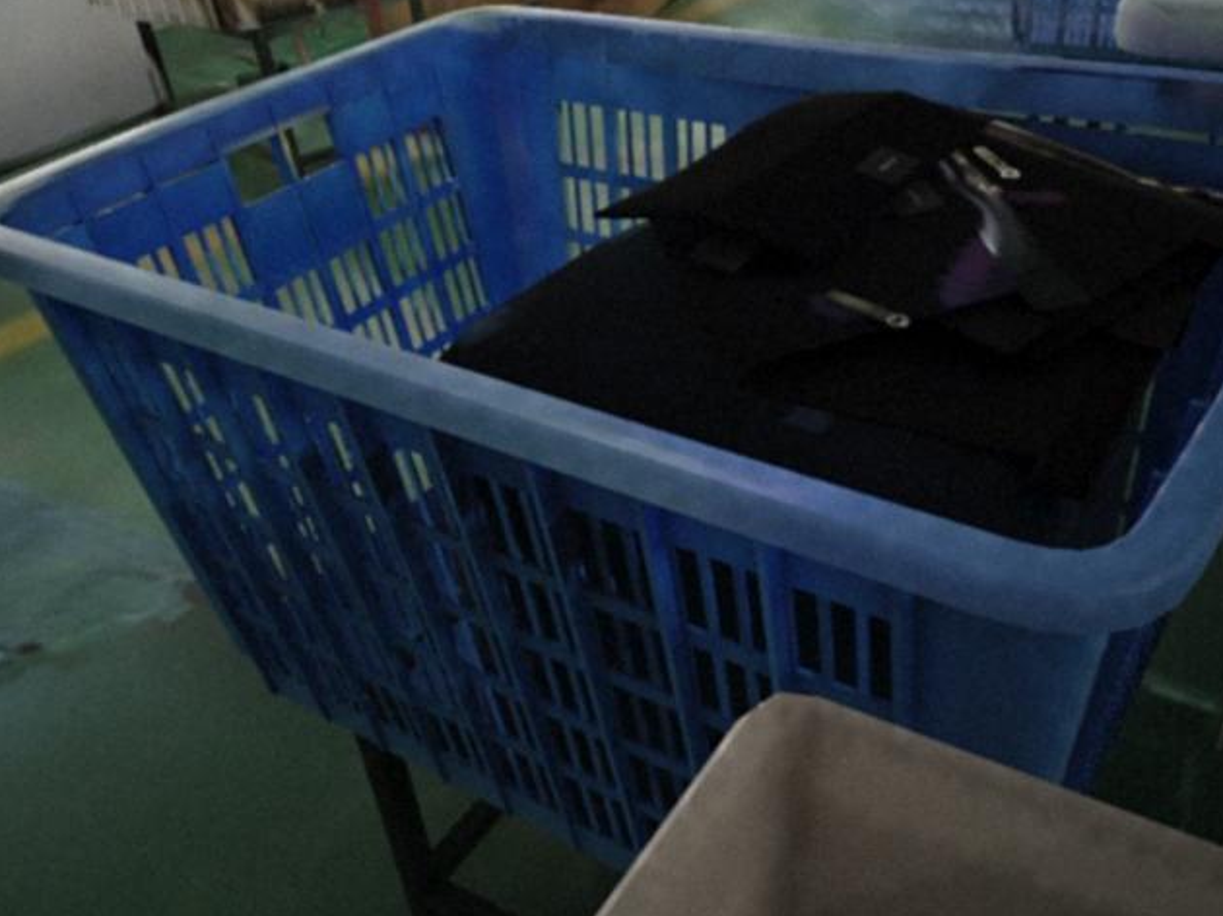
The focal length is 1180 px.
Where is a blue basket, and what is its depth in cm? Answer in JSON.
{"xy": [1022, 680], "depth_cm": 44.7}
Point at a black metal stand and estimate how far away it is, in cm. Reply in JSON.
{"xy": [402, 812], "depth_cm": 96.4}
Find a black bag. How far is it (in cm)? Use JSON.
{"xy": [890, 136], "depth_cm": 67.7}
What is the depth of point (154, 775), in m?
1.248
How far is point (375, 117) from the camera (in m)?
0.918
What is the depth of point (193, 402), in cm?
67.7
